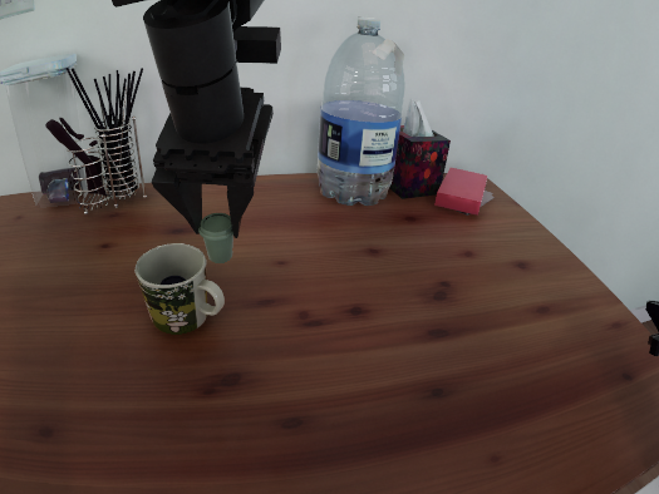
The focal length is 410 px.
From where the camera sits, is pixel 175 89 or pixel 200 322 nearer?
pixel 175 89

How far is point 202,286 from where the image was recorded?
1.378 feet

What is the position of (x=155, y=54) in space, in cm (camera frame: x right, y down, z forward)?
(-11.3, -12.8, 23.5)

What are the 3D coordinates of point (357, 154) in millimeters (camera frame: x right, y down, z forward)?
(47, -154, 680)

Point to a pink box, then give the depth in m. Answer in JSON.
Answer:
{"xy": [466, 184], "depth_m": 0.790}

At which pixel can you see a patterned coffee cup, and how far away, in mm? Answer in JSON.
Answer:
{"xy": [186, 301], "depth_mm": 420}

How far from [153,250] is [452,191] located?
21.52 inches

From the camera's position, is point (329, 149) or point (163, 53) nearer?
point (163, 53)

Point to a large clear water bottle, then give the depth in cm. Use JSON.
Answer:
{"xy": [364, 100], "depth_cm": 63.0}

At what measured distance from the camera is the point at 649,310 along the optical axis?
395 millimetres

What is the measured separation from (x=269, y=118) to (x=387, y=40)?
0.37 metres

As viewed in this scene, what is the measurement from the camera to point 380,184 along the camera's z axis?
726 mm

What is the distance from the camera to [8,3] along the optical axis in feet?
1.64

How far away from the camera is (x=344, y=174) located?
705 mm

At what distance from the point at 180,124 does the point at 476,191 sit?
0.62 meters

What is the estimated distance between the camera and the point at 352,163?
690 mm

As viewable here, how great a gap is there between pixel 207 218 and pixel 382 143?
391mm

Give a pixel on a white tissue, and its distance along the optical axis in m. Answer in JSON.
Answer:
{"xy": [418, 128], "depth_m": 0.764}

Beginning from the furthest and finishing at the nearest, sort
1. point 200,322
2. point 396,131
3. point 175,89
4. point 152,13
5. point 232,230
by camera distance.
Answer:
point 396,131 → point 200,322 → point 232,230 → point 175,89 → point 152,13

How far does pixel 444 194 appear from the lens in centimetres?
74.6

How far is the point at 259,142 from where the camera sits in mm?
325
